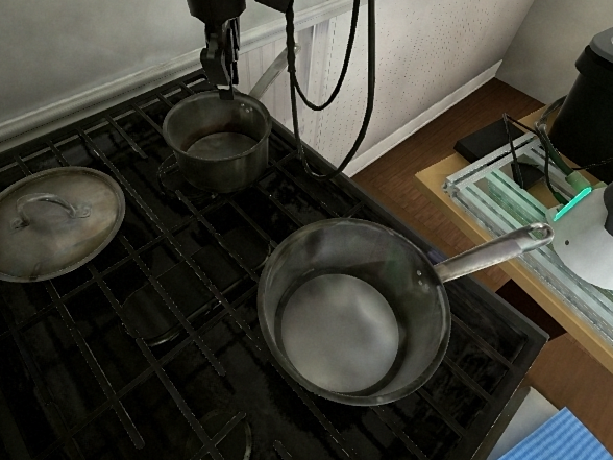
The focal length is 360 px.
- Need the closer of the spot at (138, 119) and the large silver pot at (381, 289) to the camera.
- the large silver pot at (381, 289)
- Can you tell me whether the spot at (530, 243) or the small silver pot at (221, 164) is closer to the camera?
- the spot at (530, 243)
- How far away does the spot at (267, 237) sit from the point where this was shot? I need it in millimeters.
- approximately 514 millimeters
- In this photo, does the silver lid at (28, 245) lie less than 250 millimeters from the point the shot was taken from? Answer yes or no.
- no
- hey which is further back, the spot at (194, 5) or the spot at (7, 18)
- the spot at (7, 18)
